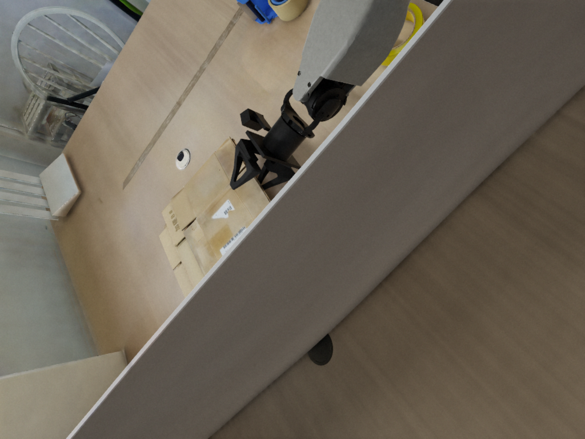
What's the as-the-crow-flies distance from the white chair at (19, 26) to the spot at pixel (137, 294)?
Around 1155mm.
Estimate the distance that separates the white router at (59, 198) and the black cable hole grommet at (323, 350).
It comes to 1082mm.
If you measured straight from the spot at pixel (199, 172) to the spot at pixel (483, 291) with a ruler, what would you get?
They're about 584mm apart.
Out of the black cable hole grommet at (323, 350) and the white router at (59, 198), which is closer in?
The black cable hole grommet is closer to the camera.
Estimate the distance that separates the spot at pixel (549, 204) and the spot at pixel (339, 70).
Best guess: 358mm.
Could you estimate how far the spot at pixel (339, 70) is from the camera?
About 461mm.
